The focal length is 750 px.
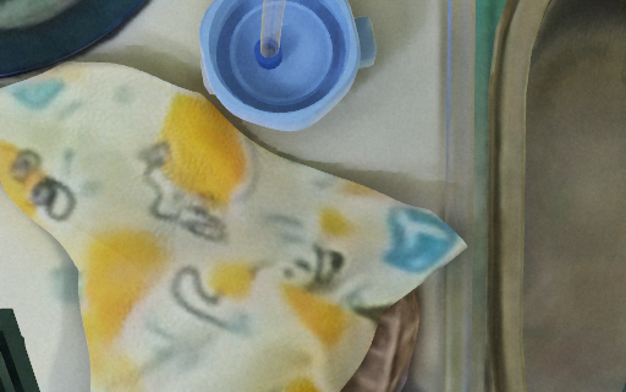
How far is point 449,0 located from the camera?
32.7 cm

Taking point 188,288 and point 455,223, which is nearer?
point 188,288

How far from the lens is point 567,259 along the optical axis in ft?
1.571

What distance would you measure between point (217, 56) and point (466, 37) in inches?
4.27

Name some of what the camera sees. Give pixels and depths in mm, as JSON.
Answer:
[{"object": "blue lid", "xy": [283, 54], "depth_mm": 303}, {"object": "yellow print dish cloth", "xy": [171, 270], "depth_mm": 291}]

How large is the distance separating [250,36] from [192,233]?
0.273 feet

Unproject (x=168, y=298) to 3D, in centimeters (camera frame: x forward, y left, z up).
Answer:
(28.7, 5.6, -3.9)

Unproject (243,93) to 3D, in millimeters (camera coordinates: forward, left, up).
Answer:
(302, 28, 41)

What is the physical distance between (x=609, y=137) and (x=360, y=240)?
261 millimetres

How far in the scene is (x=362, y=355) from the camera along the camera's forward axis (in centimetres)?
29.2

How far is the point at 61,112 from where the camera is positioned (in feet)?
1.051

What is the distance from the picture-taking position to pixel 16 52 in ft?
1.060

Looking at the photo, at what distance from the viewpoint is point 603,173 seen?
1.592ft

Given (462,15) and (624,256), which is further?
(624,256)

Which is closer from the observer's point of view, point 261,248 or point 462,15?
point 261,248

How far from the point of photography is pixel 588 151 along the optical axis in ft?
1.591

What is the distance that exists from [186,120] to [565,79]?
281 millimetres

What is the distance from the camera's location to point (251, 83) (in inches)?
11.88
